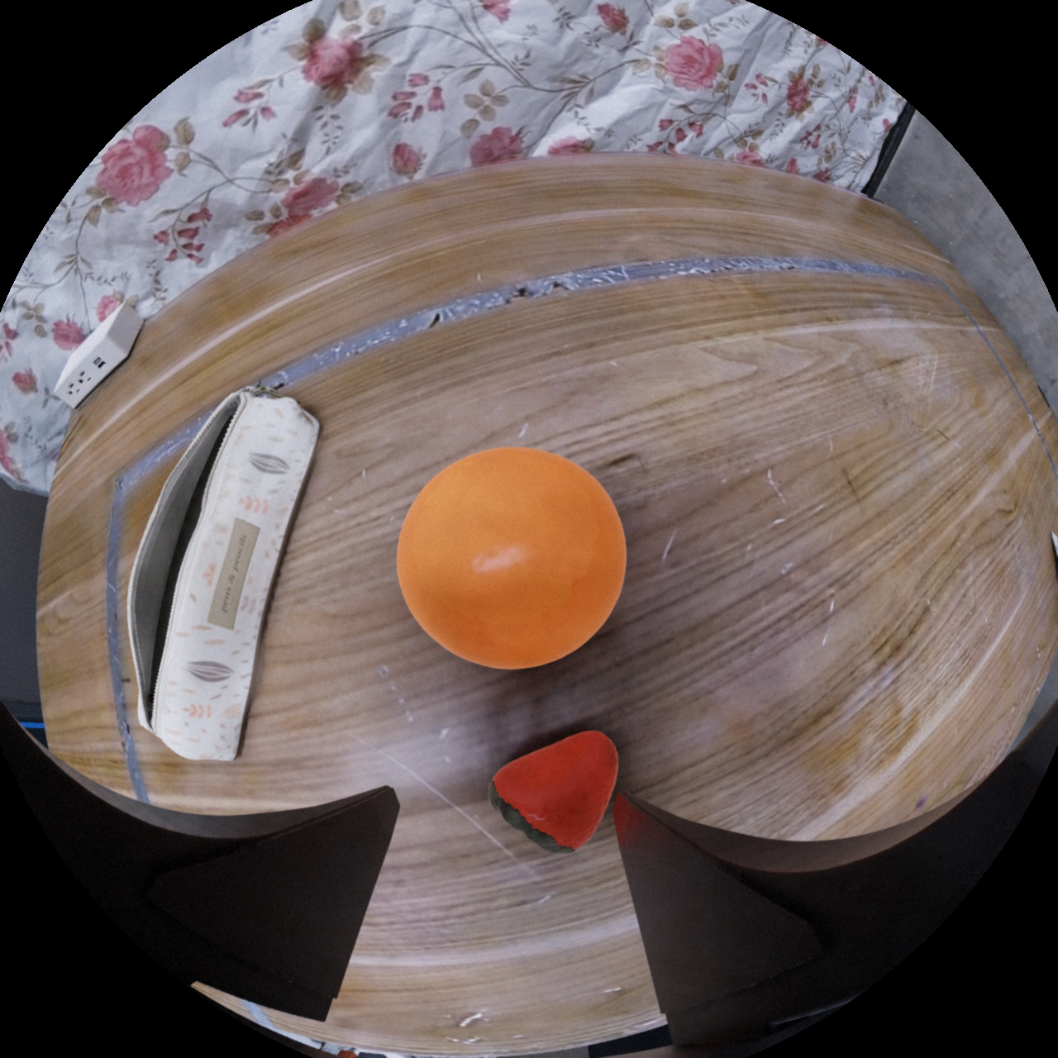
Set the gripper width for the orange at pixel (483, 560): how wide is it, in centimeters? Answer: 6.7 cm
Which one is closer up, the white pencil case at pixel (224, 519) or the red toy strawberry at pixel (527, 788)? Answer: the red toy strawberry
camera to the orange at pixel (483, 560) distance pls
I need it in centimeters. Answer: 9.6 cm
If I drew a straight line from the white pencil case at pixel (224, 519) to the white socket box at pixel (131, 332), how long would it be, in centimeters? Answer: 41.5 cm
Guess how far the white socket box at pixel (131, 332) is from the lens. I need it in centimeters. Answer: 25.1 cm
